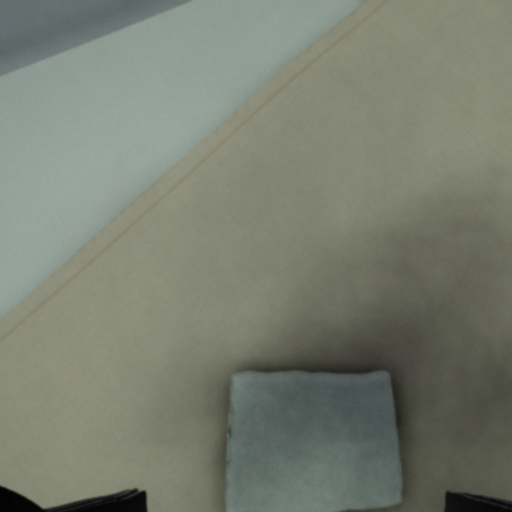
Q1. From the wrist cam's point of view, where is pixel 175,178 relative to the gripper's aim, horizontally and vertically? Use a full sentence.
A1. The planar move that aligns the end effector with pixel 175,178 is 2.3 inches to the left and 2.9 inches up.

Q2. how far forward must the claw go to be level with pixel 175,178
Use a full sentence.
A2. Along where the gripper points, the separation between its tips and pixel 175,178 is 4.4 inches.

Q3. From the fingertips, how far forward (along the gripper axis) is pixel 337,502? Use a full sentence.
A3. The axial distance from the jaws to pixel 337,502 is 1.1 inches.

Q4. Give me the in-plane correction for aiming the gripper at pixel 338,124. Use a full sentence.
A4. Aligning the claw with pixel 338,124 in the gripper's own frame takes 0.8 inches to the right and 3.8 inches up.

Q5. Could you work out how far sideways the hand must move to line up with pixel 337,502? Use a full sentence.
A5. Seen from the wrist camera, pixel 337,502 is offset from the fingertips by 0.6 inches to the right.

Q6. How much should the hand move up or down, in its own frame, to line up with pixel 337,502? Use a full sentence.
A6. The up/down move of the end effector in its own frame that lines it up with pixel 337,502 is 1.6 inches down.

